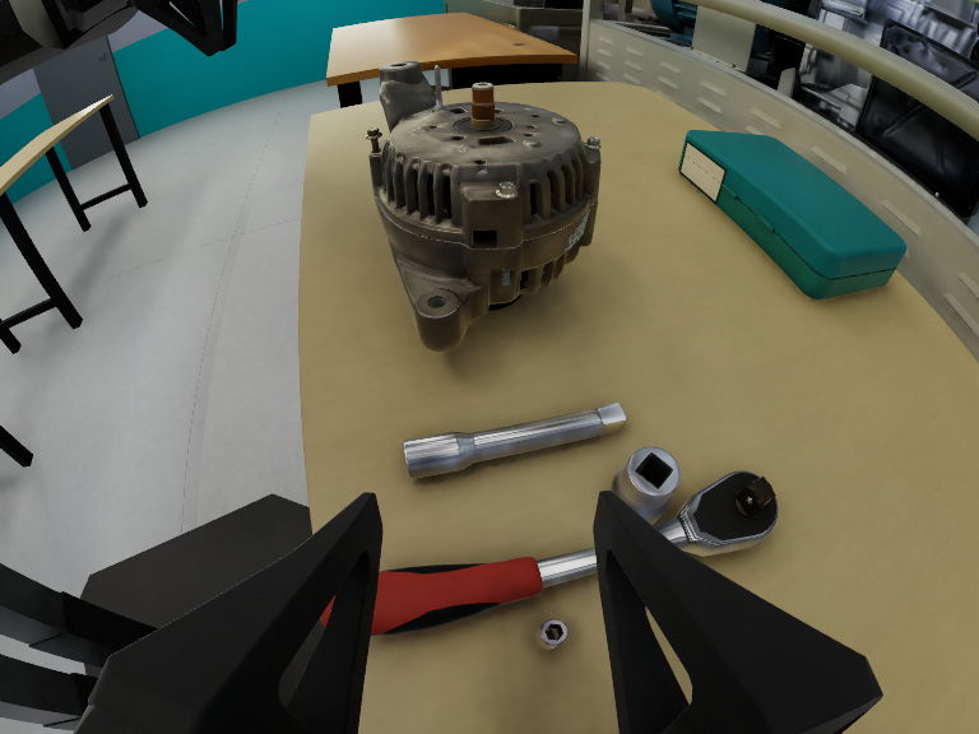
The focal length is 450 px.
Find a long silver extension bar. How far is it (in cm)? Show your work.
Location: (473, 447)
Edges: (406, 460), (625, 420)
Size in the image = √((625 − 406)² + (460 − 420)²) = 223 px
Physical size ≈ 12.2 cm
Distance = focal length × physical size / size in the image = 450 × 12.2 / 223 = 24.6 cm
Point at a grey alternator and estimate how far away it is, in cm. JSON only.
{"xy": [460, 296], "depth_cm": 24.6}
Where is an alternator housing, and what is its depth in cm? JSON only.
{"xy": [532, 144], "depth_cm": 21.9}
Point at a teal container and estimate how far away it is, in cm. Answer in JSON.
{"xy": [768, 201], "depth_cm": 35.1}
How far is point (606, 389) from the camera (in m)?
0.277
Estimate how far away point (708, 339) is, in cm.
30.3
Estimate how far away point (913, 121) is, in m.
0.363
